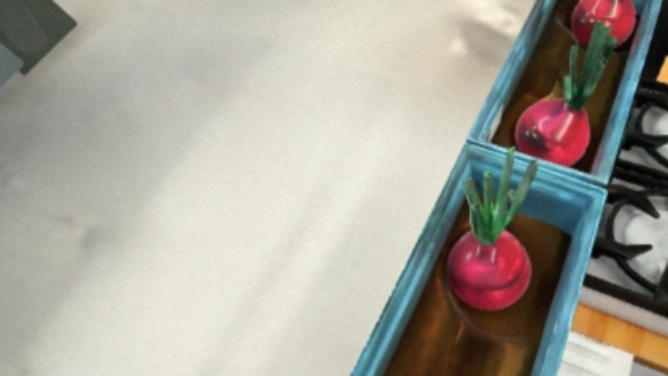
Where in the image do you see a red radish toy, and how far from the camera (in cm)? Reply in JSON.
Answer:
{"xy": [494, 281], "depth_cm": 34.3}

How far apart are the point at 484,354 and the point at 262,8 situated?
5.211 ft

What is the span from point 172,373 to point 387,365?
2.840 feet

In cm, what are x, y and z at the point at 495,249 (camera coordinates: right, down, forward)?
(9.9, 3.8, 34.2)

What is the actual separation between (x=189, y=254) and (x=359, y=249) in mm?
365

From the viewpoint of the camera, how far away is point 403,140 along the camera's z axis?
1.38 meters

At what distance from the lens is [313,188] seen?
52.04 inches

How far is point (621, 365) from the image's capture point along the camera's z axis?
0.46 m

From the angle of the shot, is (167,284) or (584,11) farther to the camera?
(167,284)

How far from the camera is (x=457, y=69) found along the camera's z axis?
150.6 cm

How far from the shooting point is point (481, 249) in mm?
344

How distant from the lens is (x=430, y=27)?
161.9 cm

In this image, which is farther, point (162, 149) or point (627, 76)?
point (162, 149)

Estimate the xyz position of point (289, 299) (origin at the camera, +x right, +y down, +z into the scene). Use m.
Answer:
(-0.088, 0.223, 1.161)

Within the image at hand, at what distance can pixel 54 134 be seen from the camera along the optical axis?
1.52 m

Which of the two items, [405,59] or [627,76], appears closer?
[627,76]

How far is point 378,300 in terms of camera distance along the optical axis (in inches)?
44.70

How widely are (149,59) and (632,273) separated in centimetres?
148.6
